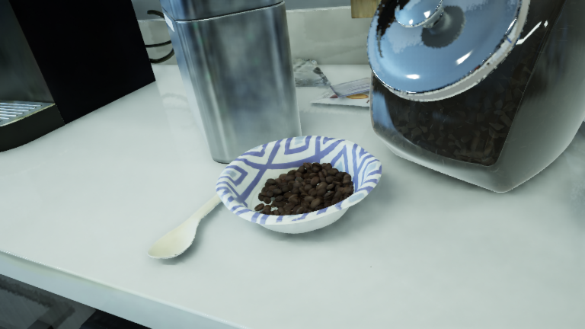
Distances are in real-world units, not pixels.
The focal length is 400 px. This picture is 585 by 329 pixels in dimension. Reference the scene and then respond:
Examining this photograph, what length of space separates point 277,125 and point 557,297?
315mm

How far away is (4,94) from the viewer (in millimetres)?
713

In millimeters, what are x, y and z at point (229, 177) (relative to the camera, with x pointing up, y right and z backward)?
(-13, -60, -382)

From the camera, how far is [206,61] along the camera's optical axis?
0.417 metres

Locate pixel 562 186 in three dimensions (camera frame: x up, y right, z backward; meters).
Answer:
(-0.020, 0.244, -0.360)

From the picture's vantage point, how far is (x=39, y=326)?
1.521 ft

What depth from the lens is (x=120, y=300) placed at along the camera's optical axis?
33.1cm

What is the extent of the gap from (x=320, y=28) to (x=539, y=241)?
572 millimetres

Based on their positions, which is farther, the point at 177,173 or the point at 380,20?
the point at 177,173

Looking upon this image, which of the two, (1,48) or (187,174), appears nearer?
(187,174)

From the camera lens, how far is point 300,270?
312 mm

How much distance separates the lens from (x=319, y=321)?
0.269 metres

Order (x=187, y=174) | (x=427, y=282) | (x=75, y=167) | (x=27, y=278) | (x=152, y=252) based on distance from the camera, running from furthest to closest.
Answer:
(x=75, y=167) > (x=187, y=174) > (x=27, y=278) > (x=152, y=252) > (x=427, y=282)

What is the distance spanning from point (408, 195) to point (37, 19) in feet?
2.017

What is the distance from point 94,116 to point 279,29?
433 millimetres

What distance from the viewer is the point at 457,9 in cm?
30.3

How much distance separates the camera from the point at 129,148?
1.842 ft
